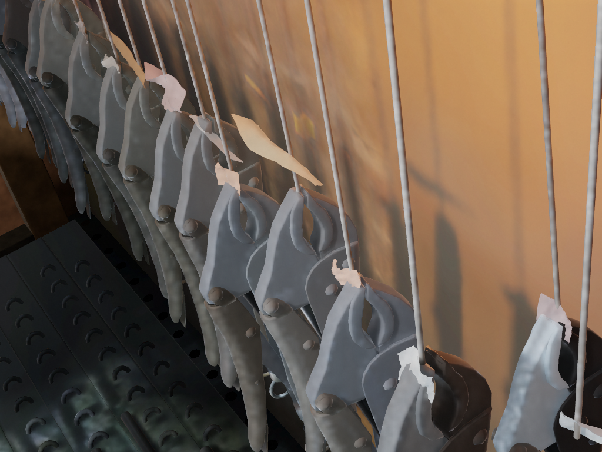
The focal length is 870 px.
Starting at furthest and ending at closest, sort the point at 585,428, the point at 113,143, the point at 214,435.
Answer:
the point at 214,435
the point at 113,143
the point at 585,428

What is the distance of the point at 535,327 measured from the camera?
354 millimetres

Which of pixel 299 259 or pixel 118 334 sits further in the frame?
pixel 118 334

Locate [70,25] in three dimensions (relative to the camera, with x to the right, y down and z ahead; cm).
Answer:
(-18.3, -15.9, 69.2)

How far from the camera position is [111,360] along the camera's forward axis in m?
1.138

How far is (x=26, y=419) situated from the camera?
1.085m

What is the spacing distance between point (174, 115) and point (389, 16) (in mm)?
306

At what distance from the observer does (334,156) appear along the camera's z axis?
1.121ft

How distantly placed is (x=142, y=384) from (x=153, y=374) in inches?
0.75

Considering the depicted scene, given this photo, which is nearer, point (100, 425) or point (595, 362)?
point (595, 362)

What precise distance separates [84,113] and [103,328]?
0.606 m

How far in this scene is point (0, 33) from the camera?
75.2 cm

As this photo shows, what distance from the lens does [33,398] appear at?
1110mm

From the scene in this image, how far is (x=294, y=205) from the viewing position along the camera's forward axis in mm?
419

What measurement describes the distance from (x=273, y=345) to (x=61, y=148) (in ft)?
1.135

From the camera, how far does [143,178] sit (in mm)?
577

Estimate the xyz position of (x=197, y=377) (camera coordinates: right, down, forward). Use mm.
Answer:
(-129, 189, 1089)
